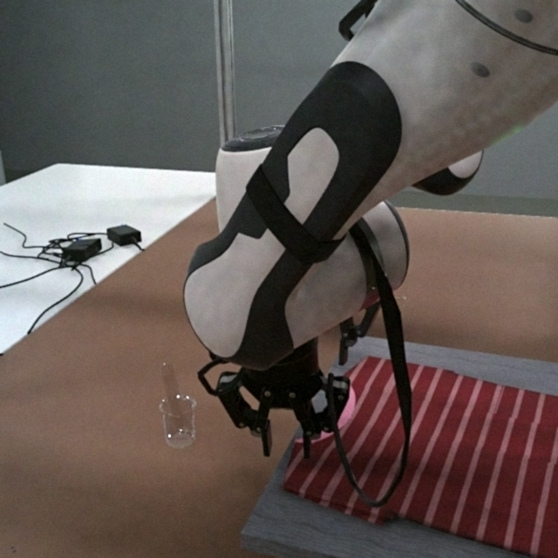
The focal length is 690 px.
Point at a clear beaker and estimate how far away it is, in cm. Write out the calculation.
Location: (179, 427)
Edges: (163, 421), (195, 421)
Apparent span = 195 - 163 = 32 px
Physical span ~ 4.3 cm
Depth = focal length * physical span / apparent span = 690 * 4.3 / 32 = 92.7 cm
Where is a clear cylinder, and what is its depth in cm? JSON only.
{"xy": [171, 384], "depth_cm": 87.5}
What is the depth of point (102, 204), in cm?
205.8
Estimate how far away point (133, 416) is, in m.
1.018
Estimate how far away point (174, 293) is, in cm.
143.2
